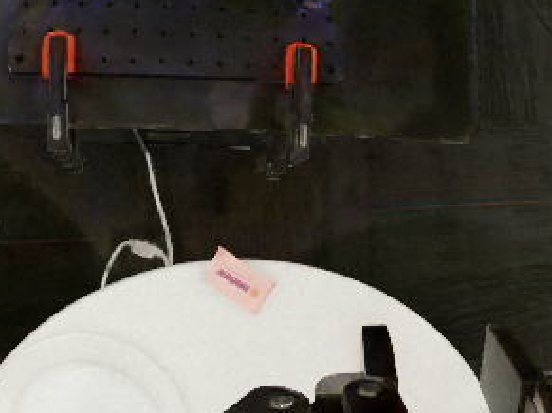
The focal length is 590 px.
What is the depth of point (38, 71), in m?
0.437
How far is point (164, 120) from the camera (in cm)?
48.8
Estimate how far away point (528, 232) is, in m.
1.525
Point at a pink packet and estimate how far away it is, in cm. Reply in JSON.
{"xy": [228, 266], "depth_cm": 51.1}
